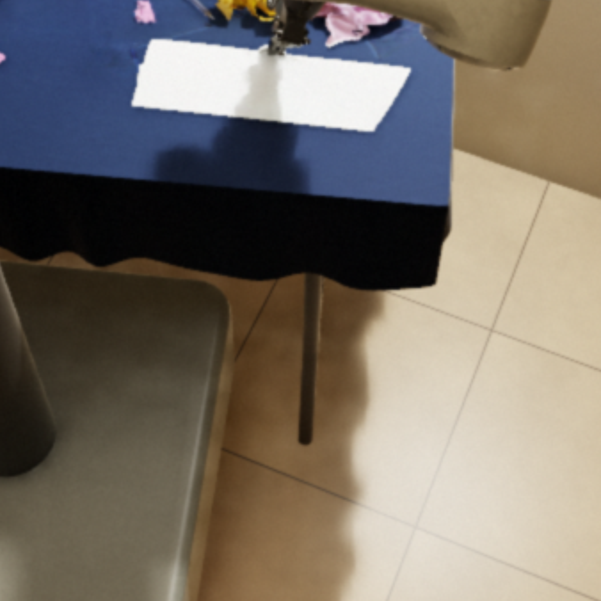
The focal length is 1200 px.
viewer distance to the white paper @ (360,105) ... 4.8 ft
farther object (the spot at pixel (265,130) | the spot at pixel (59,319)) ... the spot at pixel (59,319)
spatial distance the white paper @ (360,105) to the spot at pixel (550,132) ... 2.9 ft
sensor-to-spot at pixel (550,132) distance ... 7.4 ft
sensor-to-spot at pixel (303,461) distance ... 6.7 ft
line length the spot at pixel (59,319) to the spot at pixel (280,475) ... 1.5 ft
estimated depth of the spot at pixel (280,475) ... 6.7 ft
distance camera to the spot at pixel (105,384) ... 6.0 ft
